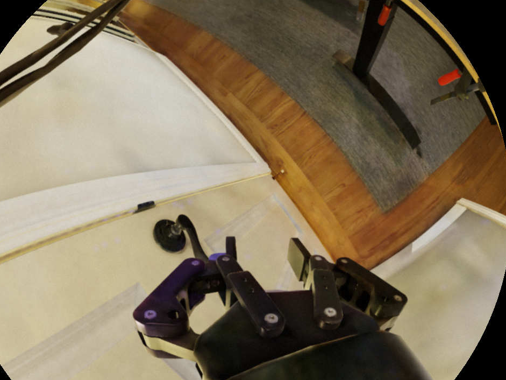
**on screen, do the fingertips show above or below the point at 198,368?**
Above.

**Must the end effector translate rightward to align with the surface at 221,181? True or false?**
False.

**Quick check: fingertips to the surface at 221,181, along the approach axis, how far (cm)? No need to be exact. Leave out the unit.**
43

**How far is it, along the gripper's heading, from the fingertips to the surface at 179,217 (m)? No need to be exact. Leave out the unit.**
0.13

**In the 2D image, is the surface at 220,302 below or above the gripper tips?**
Below.

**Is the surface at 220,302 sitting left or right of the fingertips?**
left

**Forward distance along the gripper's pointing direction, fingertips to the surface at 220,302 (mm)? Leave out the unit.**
113

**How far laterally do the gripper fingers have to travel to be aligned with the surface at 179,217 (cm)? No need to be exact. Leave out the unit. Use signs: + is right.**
-11

